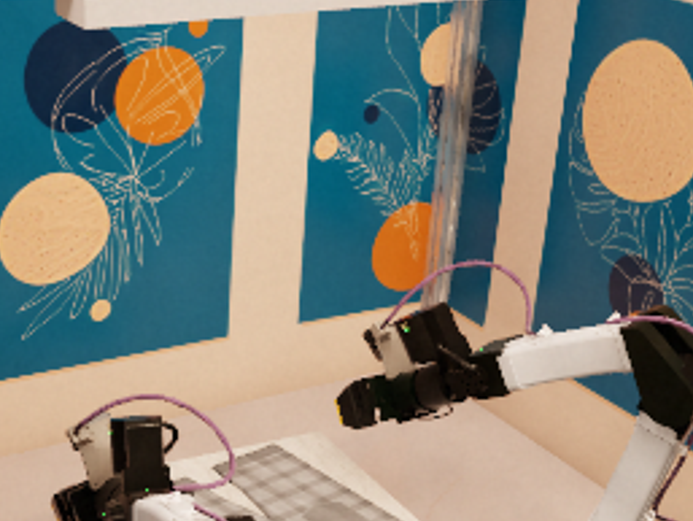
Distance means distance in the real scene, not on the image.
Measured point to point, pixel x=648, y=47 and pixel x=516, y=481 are 67 centimetres apart.
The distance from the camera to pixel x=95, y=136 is 210 centimetres.
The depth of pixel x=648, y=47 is 208 centimetres.
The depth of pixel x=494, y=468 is 227 centimetres.
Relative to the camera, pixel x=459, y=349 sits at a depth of 186 centimetres.
